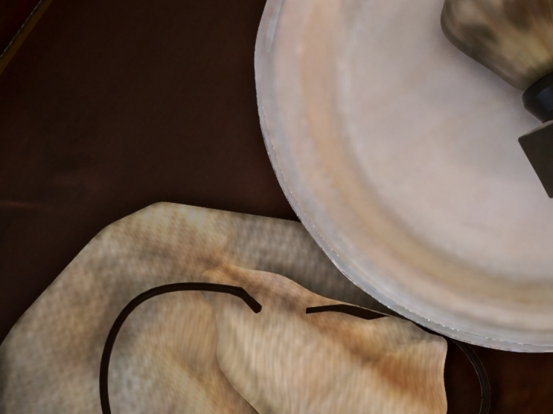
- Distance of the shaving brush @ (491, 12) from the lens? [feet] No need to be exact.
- Roughly 4 feet.
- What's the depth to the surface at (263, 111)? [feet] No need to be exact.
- Around 4 feet.
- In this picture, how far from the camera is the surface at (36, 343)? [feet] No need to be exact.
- It's roughly 4 feet from the lens.
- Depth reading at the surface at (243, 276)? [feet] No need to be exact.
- 4 feet or so.
